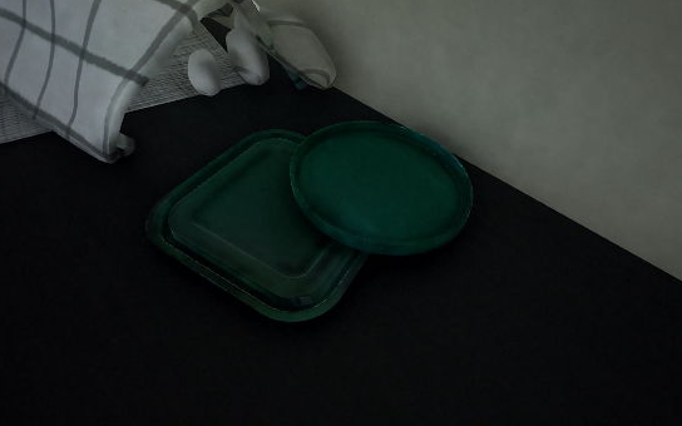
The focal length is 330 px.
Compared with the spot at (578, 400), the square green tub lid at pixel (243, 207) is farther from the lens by 4.1 cm.
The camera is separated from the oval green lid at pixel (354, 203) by 14.8 cm.
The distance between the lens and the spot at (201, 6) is 16.0 cm.
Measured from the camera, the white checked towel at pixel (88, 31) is 15.8 cm away.
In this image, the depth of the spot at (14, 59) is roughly 19.5 cm.
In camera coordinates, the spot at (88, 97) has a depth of 15.9 cm.
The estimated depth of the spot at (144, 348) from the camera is 11.3 cm.
